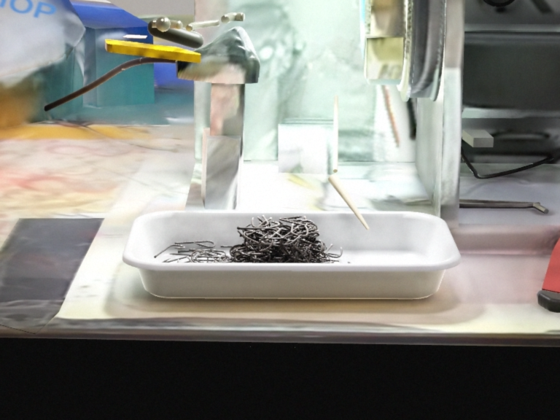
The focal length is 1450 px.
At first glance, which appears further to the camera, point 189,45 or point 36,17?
point 36,17

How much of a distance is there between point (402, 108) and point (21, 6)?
387 millimetres

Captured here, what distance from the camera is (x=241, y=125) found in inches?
33.57

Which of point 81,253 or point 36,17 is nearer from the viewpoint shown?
point 81,253

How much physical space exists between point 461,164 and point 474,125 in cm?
2.8

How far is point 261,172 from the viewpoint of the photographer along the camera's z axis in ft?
3.099

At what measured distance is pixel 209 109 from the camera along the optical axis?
95.8 cm

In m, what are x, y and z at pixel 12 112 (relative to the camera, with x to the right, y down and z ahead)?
(-0.215, -0.078, 1.165)

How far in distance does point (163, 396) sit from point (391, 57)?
0.221 m

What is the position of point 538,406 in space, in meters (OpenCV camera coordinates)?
(0.129, 0.098, 0.719)

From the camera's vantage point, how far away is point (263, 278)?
736 mm

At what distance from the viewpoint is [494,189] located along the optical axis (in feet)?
2.971

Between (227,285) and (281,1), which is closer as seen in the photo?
(227,285)

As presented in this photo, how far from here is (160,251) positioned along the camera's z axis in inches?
32.18

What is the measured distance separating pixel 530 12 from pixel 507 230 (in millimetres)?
183

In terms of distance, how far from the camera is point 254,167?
3.144 ft

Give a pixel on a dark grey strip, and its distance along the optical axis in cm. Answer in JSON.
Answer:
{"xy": [52, 262], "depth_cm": 81.1}

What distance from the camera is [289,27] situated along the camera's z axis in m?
0.944
